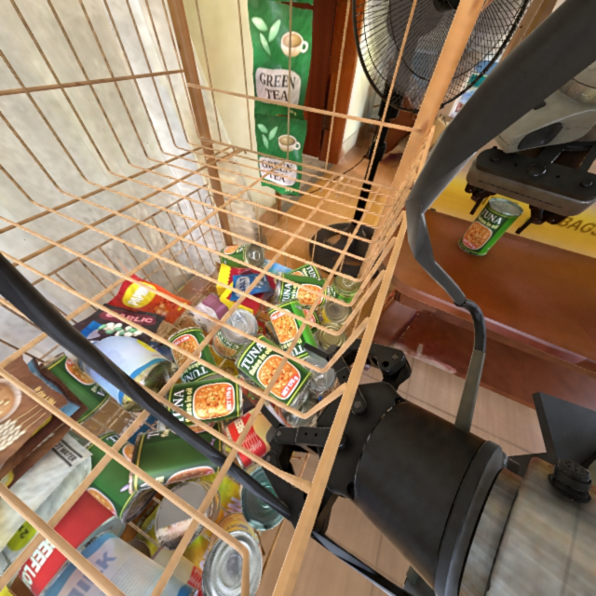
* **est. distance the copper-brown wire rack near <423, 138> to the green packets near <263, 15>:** 0.229 m.
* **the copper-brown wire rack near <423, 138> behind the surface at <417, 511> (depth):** 0.165 m.
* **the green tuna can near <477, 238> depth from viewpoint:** 0.421 m.
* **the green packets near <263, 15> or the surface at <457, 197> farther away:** The surface at <457, 197>.
